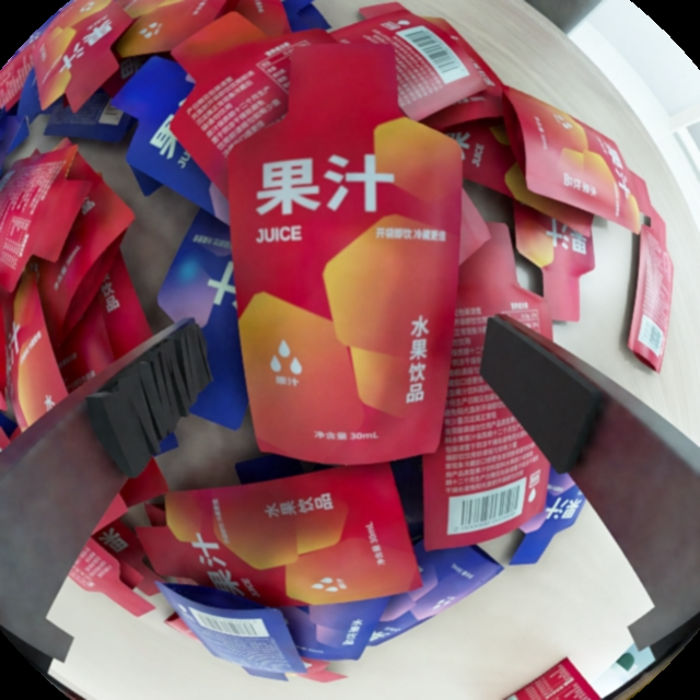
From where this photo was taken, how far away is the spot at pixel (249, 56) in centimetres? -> About 6.8 cm.
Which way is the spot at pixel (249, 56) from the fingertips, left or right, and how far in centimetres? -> Left: 3.2 cm.
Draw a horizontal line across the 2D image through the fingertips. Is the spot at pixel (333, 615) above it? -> No.
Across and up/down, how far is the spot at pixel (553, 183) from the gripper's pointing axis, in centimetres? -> Right: 9.3 cm / up: 6.3 cm.
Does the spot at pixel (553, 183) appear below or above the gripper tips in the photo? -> Above.
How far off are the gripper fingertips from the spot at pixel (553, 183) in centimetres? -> About 11.9 cm.
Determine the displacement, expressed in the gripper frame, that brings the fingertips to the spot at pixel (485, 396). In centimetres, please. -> Right: 5.1 cm / down: 2.3 cm / forward: 0.8 cm.
